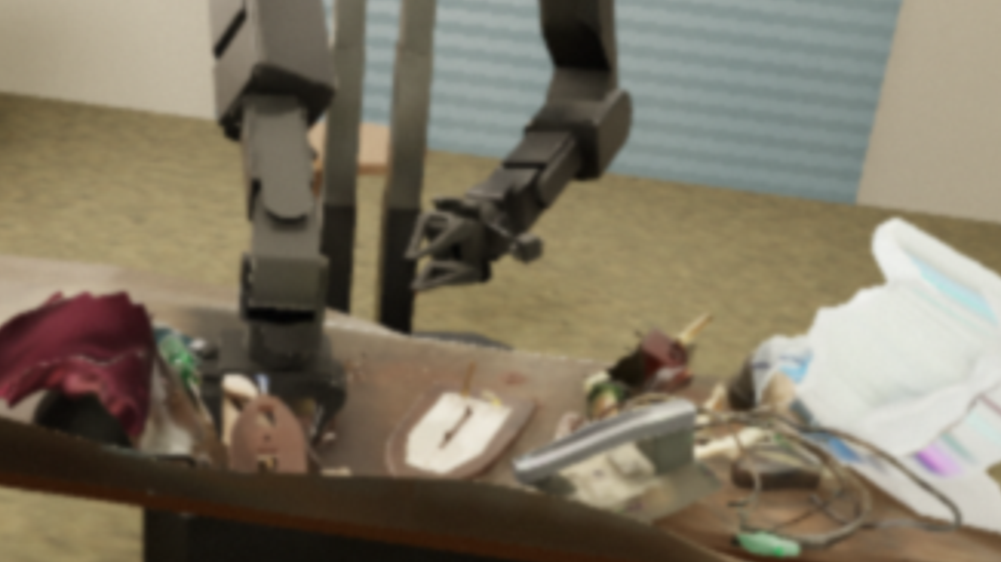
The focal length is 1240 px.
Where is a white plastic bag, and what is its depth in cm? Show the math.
Position in the image: (941, 403)
Edges: (885, 451), (989, 270)
Apparent span = sqrt((989 - 885)^2 + (451 - 270)^2) = 209 px
True span ≈ 21.1 cm
Depth = focal length * true span / apparent span = 1240 * 21.1 / 209 = 125.2 cm
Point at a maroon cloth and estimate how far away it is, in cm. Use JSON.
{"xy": [35, 351], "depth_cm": 116.4}
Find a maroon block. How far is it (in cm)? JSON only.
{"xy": [646, 366], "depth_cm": 145.1}
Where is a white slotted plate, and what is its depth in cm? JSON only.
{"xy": [452, 413], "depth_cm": 134.5}
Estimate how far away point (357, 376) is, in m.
1.419
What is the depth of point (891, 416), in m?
1.288
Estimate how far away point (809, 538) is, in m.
1.189
